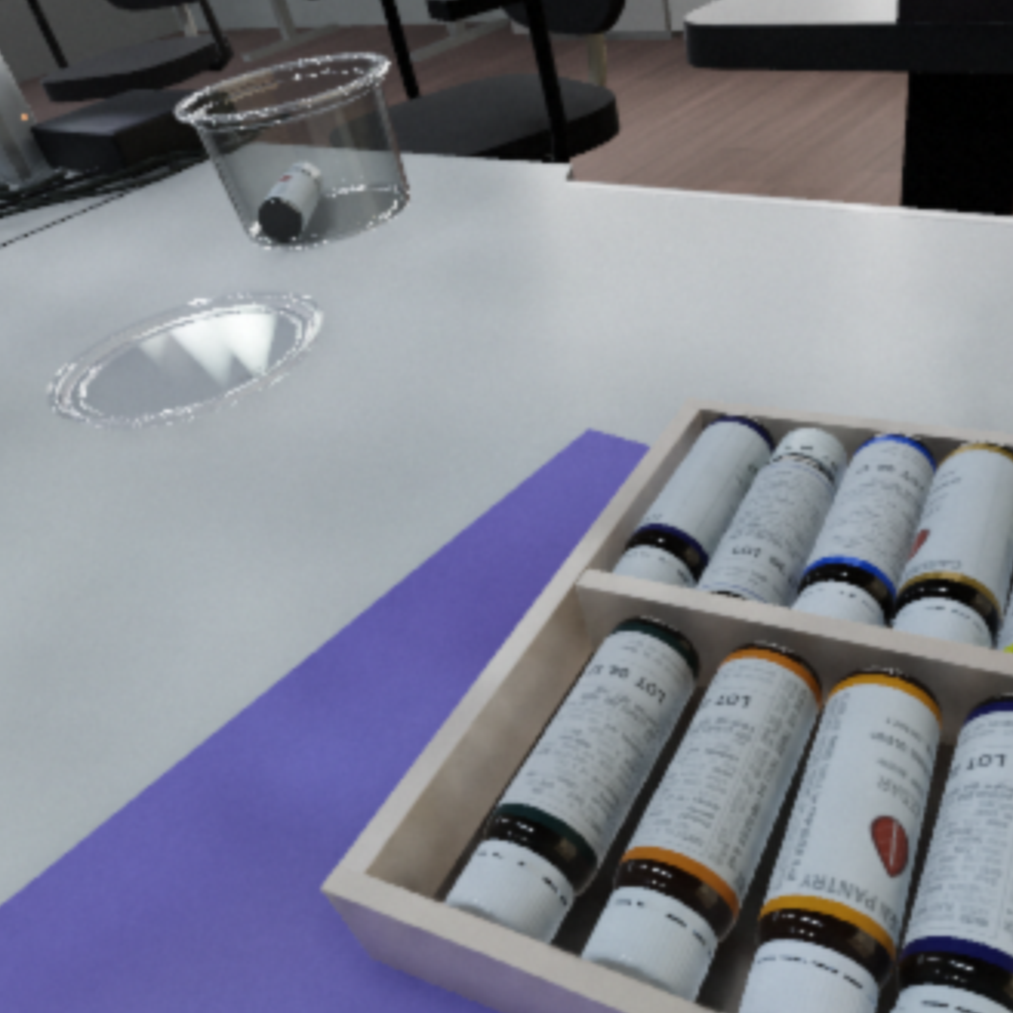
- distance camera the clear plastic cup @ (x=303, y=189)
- 19.4in
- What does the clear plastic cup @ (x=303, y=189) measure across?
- 3.8in
